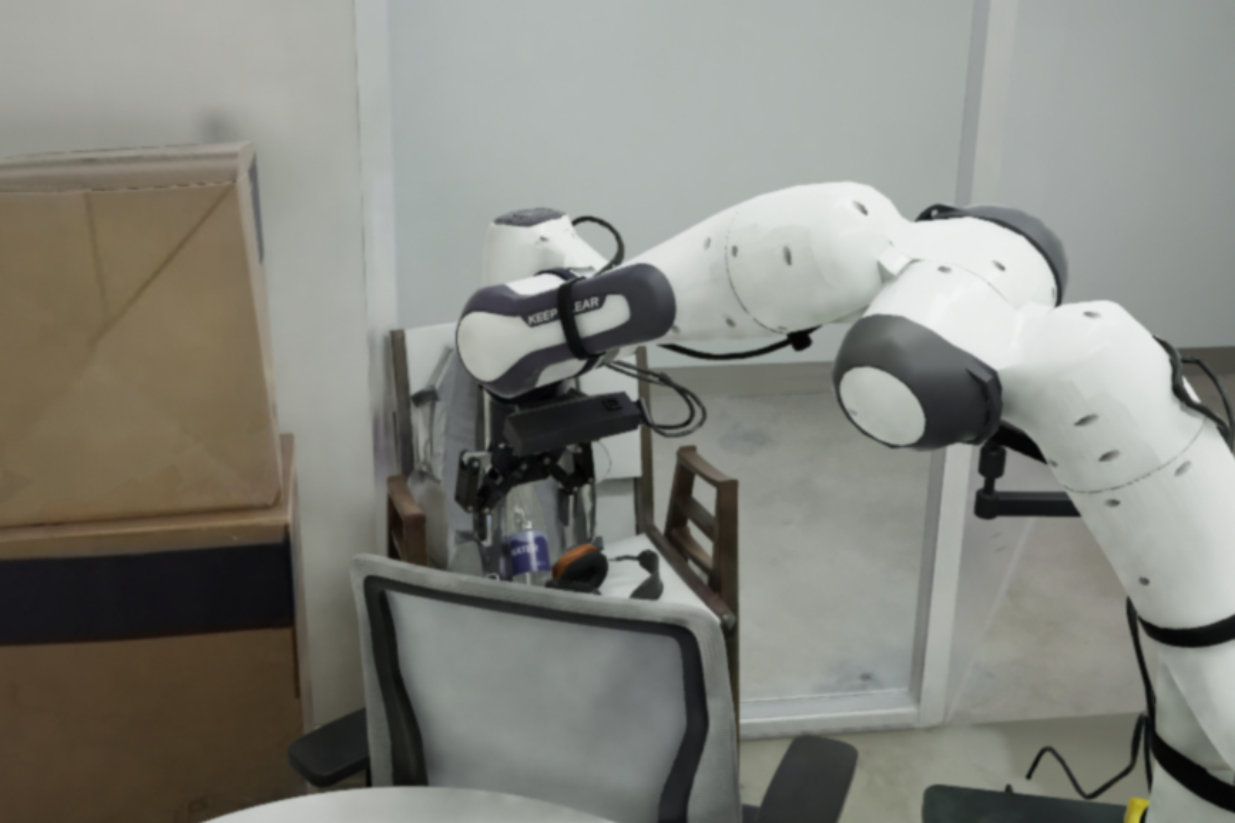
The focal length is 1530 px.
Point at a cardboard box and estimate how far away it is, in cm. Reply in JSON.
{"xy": [111, 272], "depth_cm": 222.3}
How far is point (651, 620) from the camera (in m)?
1.578
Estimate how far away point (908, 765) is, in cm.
305.6
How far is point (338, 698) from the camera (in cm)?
296.8
